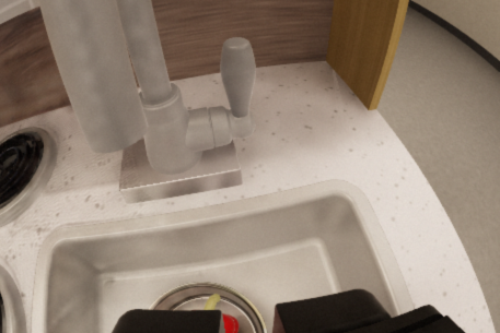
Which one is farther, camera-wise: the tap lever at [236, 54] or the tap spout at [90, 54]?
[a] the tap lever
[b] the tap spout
a
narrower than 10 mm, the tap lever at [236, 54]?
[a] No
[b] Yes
a
